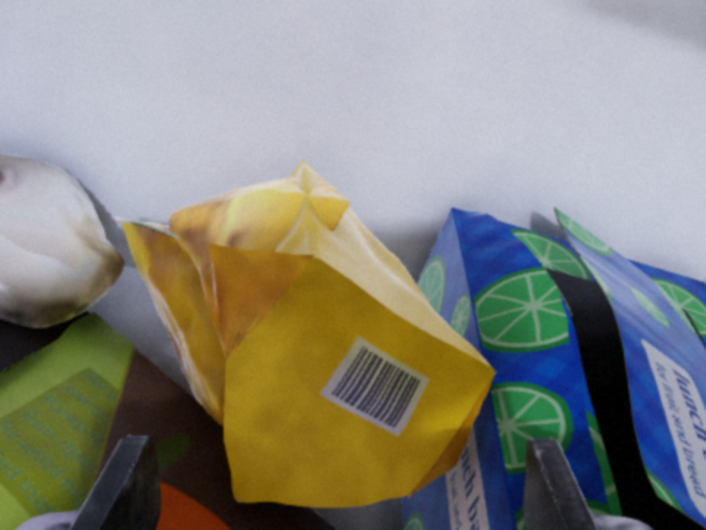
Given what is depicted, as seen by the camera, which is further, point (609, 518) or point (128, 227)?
point (128, 227)

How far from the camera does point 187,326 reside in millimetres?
256

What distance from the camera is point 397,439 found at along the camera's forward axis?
0.219 meters

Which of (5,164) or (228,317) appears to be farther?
(5,164)

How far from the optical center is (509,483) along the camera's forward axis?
21.0cm

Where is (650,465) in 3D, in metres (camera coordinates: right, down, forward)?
(0.078, 0.053, 0.197)

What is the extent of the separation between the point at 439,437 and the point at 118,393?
0.115 m

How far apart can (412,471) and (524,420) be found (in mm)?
37

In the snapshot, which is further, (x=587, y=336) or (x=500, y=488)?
(x=587, y=336)

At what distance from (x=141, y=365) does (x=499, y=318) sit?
0.131m

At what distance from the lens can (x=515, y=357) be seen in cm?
24.7

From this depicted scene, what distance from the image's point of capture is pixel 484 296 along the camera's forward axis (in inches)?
10.81

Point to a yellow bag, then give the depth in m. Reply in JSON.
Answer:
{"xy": [265, 302], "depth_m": 0.206}

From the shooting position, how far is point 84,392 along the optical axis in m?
0.261

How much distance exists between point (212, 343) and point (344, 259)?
59 millimetres

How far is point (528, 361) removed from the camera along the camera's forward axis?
244 mm

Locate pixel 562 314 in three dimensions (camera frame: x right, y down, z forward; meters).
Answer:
(0.071, 0.017, 0.255)

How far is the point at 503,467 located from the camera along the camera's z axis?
0.703ft
